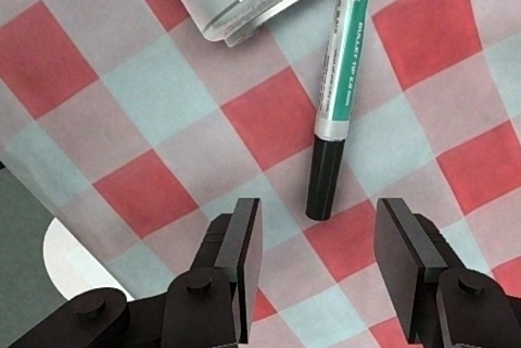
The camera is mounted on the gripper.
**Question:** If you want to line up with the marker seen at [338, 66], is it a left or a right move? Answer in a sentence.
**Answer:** In the photo, the marker seen at [338, 66] is found to the right of the gripper.

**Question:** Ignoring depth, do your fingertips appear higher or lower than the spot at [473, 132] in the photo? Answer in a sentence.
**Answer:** In the photo, the fingertips appear lower than the spot at [473, 132].

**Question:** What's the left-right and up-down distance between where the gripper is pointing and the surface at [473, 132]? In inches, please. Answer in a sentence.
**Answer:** The in-plane displacement between the gripper axis and the surface at [473, 132] amounts to 3.3 inches right and 0.4 inches up.

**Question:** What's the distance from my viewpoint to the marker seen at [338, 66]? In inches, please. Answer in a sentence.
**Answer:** The marker seen at [338, 66] lies at roughly 6.3 inches from the camera.

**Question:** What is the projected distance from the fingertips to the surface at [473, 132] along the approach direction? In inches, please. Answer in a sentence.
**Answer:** Measured along the approach axis, the fingertips are short of the surface at [473, 132] by 3.1 inches.

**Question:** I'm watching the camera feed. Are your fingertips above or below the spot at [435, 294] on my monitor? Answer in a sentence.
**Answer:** The fingertips appear above the spot at [435, 294] in the image.

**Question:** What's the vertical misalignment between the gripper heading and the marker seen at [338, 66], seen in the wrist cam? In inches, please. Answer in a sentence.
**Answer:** For the arm to point straight at the marker seen at [338, 66], its up/down shift in the gripper's own frame is 1.7 inches up.

